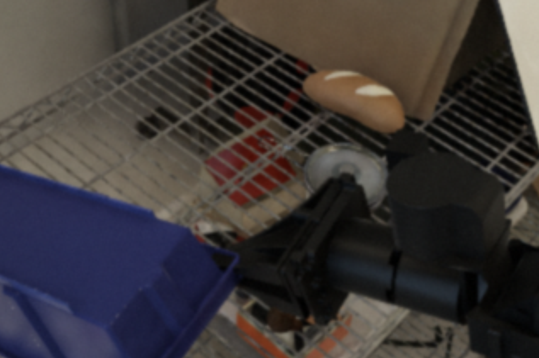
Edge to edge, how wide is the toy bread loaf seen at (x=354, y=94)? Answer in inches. Something like 2.2 inches.
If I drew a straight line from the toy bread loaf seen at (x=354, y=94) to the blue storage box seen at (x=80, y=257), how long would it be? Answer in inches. Approximately 19.3 inches.
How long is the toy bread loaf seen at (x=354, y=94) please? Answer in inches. Roughly 5.4 inches at its longest.
